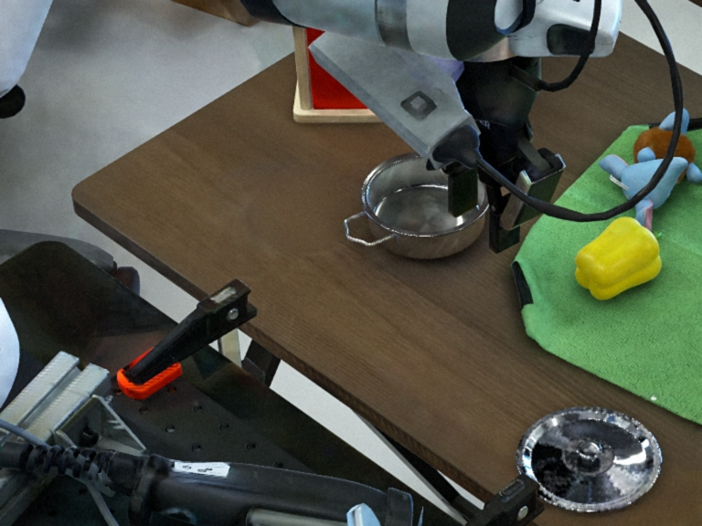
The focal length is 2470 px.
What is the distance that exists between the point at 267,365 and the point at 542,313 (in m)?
0.51

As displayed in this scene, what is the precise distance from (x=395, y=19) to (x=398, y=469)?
1241 mm

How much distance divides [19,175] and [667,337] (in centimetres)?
141.9

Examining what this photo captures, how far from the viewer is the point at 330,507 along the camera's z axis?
1.49 meters

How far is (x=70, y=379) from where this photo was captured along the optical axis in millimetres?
1609

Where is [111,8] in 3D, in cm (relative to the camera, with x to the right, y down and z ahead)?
(-31.8, -33.8, 328.1)

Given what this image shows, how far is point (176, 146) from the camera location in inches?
77.36

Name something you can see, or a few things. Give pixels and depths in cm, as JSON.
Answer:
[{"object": "yellow bell pepper", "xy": [626, 267], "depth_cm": 178.3}]

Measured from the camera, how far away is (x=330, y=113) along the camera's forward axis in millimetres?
1972

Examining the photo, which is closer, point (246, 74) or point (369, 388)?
point (369, 388)

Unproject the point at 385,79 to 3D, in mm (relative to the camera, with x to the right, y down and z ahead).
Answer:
(22, -117, 1573)

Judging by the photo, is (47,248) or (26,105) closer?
(47,248)

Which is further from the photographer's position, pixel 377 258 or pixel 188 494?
pixel 377 258

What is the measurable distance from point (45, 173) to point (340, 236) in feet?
4.00

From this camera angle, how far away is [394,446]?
2.40 m

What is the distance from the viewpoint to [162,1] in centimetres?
328.9

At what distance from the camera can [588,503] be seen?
5.447 ft

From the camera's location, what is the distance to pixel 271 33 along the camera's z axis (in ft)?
10.59
